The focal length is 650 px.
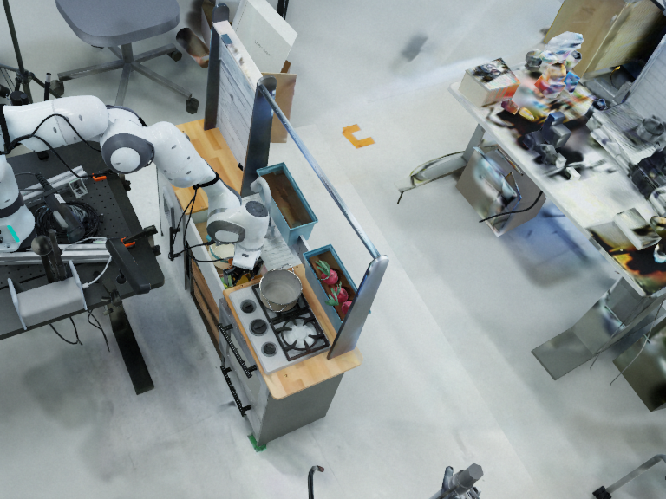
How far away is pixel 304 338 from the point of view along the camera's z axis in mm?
1947

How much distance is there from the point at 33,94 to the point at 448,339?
2265mm

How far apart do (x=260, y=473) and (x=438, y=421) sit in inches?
28.10

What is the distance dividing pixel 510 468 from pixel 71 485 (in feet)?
5.16

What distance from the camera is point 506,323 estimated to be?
2.83 metres

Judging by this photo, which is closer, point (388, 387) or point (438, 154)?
point (388, 387)

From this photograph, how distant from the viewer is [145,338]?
2500 millimetres

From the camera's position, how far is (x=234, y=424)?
236.9 cm

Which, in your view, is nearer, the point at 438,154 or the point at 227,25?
the point at 227,25

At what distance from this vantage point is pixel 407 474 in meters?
2.37

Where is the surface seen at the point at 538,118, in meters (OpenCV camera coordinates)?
(0.874, -0.558, 2.748)

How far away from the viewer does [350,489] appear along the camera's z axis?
230.8 cm

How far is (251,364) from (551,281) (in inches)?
64.29

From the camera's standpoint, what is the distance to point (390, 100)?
11.618ft

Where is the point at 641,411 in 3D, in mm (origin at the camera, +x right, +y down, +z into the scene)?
(1285, 674, 2698)

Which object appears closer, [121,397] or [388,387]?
[121,397]

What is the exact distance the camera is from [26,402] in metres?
2.28
